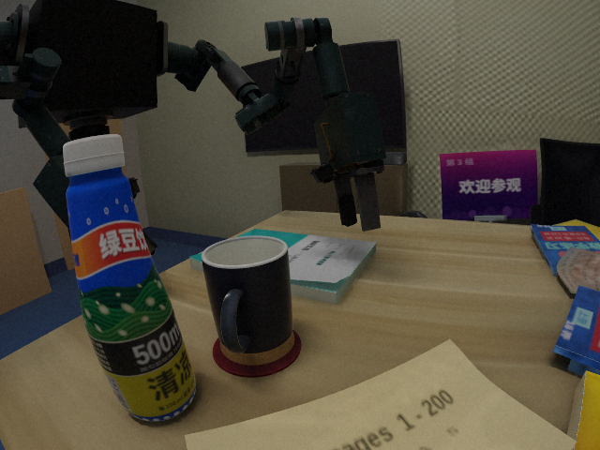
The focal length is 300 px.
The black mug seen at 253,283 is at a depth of 9.1in.
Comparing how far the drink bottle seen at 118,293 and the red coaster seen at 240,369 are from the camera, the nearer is the drink bottle.
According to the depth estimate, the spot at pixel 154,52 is 23.4in from the camera.
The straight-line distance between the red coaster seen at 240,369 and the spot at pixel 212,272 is 3.8in.
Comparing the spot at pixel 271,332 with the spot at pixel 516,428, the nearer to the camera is the spot at pixel 516,428.
